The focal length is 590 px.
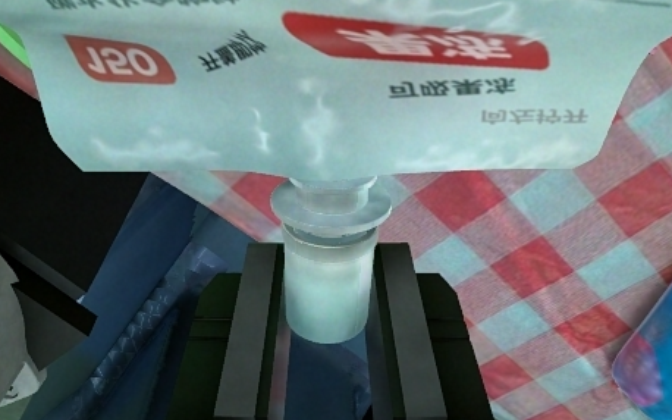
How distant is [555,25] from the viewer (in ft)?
0.204

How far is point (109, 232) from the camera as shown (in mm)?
359

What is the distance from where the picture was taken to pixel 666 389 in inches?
12.33

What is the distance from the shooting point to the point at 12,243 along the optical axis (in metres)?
0.301

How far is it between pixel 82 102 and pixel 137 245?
59.1 centimetres

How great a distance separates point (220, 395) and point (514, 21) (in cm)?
5.5

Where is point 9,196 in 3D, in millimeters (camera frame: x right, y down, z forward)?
(-177, -8, 313)

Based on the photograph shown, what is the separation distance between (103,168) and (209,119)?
0.018 meters

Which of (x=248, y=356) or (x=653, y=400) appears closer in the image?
(x=248, y=356)

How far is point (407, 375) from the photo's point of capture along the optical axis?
0.252 ft

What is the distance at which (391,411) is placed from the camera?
7.4 cm

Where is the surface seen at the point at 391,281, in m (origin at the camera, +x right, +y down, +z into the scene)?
(0.009, 0.011, 0.092)

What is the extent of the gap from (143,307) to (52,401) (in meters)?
0.121

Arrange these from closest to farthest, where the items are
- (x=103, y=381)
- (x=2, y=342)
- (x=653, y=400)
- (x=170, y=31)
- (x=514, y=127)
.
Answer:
1. (x=170, y=31)
2. (x=514, y=127)
3. (x=2, y=342)
4. (x=653, y=400)
5. (x=103, y=381)

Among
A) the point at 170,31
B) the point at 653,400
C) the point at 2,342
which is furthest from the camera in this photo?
the point at 653,400

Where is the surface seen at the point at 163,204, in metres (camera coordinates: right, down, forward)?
(-0.198, -0.006, 0.665)

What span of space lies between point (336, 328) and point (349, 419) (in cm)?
46.5

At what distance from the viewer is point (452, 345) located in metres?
0.086

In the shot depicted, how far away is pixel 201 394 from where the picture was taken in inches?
3.09

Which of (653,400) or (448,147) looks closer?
(448,147)

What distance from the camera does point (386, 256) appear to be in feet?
0.318

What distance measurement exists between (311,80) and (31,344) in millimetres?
317

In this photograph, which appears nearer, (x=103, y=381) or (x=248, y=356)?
(x=248, y=356)
